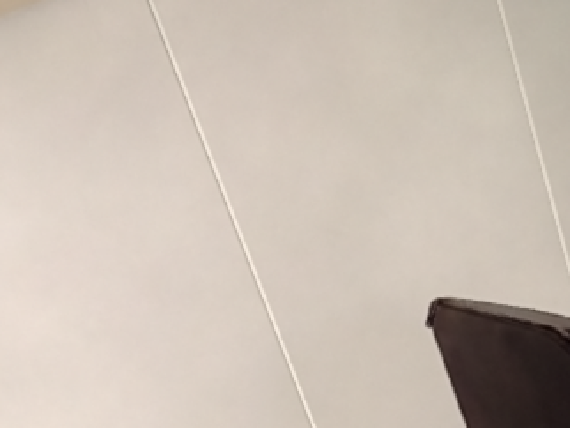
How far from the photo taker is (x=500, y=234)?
91.7 centimetres

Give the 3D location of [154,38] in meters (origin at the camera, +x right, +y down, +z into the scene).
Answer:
(-0.155, -0.204, 0.757)

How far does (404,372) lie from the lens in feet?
2.86

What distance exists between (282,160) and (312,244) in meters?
0.11

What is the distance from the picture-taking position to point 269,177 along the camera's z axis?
806 mm

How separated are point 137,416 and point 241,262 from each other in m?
0.23

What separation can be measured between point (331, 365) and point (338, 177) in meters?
0.24

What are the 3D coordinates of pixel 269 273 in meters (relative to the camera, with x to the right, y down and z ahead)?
(-0.021, 0.076, 0.807)

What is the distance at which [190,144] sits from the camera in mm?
771

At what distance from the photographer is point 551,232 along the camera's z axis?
0.94 metres

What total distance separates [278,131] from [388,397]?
378 millimetres

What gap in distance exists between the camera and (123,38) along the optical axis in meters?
0.74

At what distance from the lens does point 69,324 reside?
71.8 cm

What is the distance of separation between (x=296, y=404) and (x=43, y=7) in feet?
1.88

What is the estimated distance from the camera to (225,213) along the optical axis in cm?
78.7

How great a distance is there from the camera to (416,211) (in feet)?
2.87

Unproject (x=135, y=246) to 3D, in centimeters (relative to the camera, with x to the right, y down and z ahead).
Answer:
(-18.0, 3.9, 74.7)
